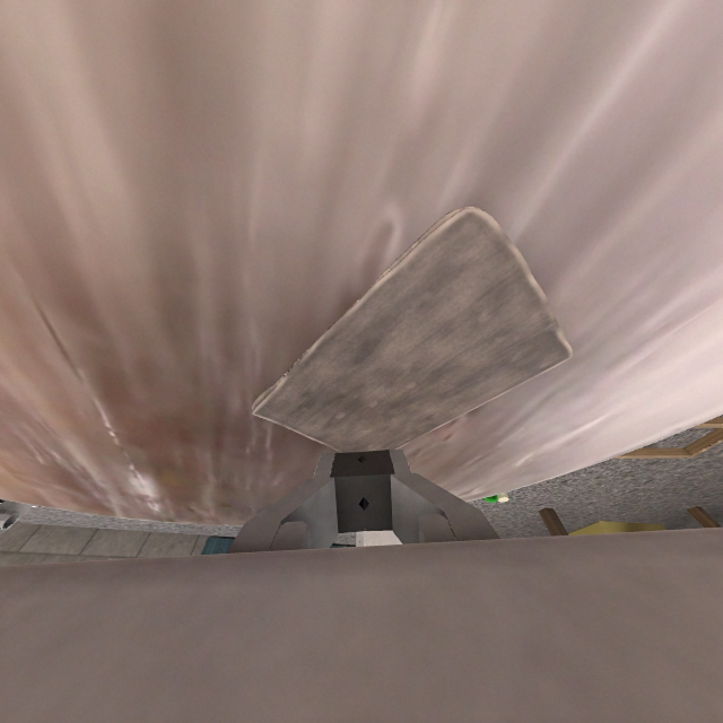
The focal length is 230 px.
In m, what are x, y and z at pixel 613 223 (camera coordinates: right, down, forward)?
(0.067, -0.036, 0.061)

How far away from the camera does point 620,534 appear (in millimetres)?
34

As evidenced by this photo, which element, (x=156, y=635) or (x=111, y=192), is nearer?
(x=156, y=635)

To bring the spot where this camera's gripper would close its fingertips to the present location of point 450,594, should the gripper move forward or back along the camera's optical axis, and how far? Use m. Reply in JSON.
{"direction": "back", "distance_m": 0.059}

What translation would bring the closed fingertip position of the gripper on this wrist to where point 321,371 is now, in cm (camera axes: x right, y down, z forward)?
(-1.6, -3.6, 0.2)

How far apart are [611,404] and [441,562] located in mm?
137

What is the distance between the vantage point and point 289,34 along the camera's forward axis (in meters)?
0.04

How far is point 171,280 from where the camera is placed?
67mm

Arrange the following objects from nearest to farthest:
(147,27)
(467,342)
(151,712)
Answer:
(151,712) → (147,27) → (467,342)

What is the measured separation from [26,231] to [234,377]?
63mm

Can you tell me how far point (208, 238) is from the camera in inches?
2.38

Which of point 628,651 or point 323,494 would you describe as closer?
point 628,651

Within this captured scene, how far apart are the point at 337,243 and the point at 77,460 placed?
19.3 centimetres

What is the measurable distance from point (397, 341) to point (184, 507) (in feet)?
0.71

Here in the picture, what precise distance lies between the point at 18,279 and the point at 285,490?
15.7 centimetres

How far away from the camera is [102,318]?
0.245 feet

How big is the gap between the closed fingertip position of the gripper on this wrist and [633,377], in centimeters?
12.2

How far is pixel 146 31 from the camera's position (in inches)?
1.57

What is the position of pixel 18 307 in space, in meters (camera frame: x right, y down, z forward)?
(-0.107, -0.017, 0.072)

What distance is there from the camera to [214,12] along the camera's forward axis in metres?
0.04

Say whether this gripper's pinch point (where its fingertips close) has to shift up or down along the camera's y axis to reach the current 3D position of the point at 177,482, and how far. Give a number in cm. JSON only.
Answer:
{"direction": "down", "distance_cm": 4.1}

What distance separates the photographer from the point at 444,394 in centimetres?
9.9

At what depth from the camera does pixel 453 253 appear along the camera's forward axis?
2.44 inches

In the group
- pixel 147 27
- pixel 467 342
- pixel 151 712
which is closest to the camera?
pixel 151 712

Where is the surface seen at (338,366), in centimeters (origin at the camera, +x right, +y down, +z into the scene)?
(-0.9, 0.2, 8.6)

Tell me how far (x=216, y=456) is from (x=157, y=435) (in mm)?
30
